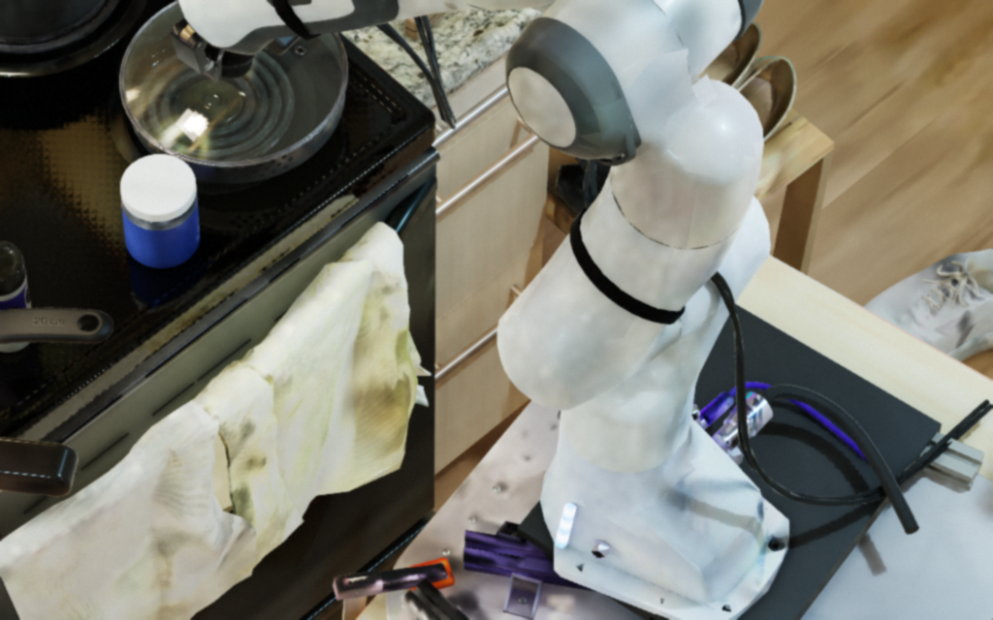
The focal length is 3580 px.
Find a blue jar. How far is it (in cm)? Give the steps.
Position in the image: (179, 245)
Edges: (125, 235), (198, 227)
Span in pixels = √((198 − 125)² + (235 − 227)²) = 73 px
Actual span ≈ 6.5 cm
Depth = focal length × actual span ÷ span in pixels = 3580 × 6.5 ÷ 73 = 318.8 cm
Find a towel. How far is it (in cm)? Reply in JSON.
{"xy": [272, 406], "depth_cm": 319.2}
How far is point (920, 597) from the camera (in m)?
3.158
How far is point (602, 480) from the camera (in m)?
3.043
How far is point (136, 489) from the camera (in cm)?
311.0
